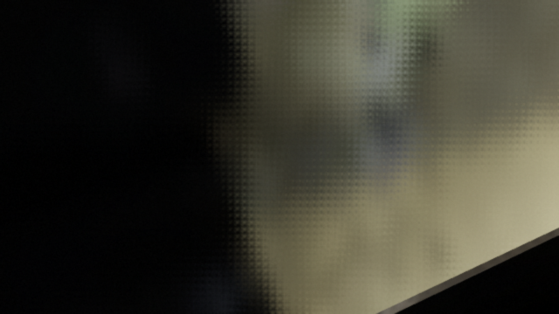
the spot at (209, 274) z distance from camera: 46.0 cm.
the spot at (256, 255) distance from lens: 47.5 cm.
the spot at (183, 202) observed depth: 42.0 cm.
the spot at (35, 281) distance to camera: 39.1 cm.
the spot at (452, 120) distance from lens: 51.5 cm.
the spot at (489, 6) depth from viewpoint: 47.7 cm.
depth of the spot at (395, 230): 54.4 cm.
